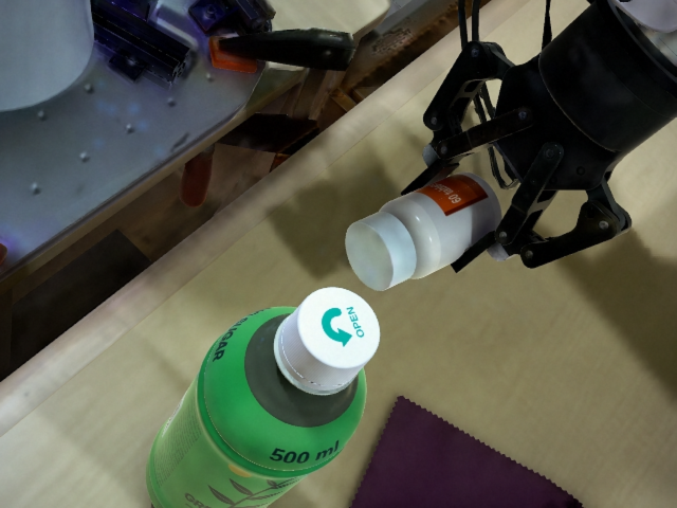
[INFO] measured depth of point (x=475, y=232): 49.7 cm.
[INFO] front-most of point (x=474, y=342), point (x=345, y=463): Point (x=345, y=463).
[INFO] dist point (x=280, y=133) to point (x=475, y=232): 25.7 cm.
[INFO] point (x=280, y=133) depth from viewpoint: 69.8 cm.
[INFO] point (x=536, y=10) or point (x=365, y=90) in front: Point (x=536, y=10).
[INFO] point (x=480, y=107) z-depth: 61.4 cm.
